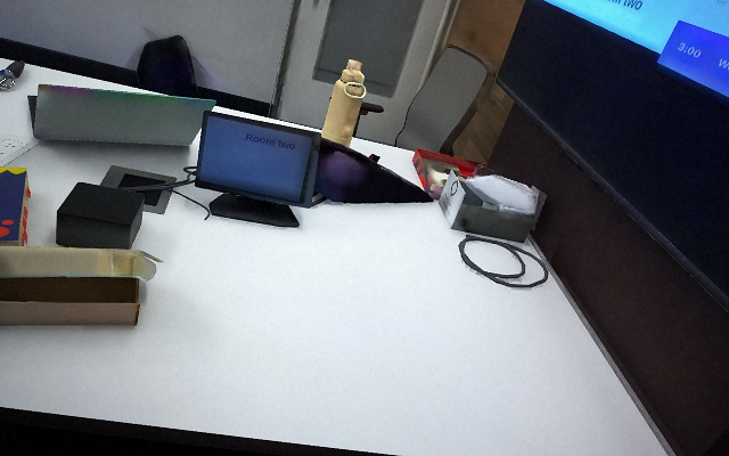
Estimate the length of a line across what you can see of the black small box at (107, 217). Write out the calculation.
True span ≈ 15.2 cm
Endpoints: (56, 212), (142, 222)
Span in pixels = √((142 - 56)² + (222 - 212)²) = 87 px
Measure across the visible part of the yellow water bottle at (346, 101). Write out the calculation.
True span ≈ 8.8 cm
Endpoints: (331, 97), (360, 106)
Span in pixels = √((360 - 331)² + (106 - 97)²) = 30 px
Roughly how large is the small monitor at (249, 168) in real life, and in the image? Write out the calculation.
True span ≈ 25.0 cm
Endpoints: (197, 160), (315, 180)
Span in pixels = √((315 - 197)² + (180 - 160)²) = 120 px
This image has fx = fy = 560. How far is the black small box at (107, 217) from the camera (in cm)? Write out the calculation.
Depth = focal length · true span / span in pixels = 560 · 15.2 / 87 = 97.8 cm
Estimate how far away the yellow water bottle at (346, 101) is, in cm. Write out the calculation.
Depth = focal length · true span / span in pixels = 560 · 8.8 / 30 = 164.3 cm
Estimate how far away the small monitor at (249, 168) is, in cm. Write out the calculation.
Depth = focal length · true span / span in pixels = 560 · 25.0 / 120 = 116.7 cm
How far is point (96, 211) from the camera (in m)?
0.968
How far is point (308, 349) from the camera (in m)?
0.927
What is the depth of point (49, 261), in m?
0.778
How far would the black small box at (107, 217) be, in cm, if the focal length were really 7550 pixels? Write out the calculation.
Depth = focal length · true span / span in pixels = 7550 · 15.2 / 87 = 1319.1 cm
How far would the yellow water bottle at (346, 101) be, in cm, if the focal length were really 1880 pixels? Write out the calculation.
Depth = focal length · true span / span in pixels = 1880 · 8.8 / 30 = 551.5 cm
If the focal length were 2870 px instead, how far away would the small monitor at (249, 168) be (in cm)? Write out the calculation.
Depth = focal length · true span / span in pixels = 2870 · 25.0 / 120 = 597.9 cm
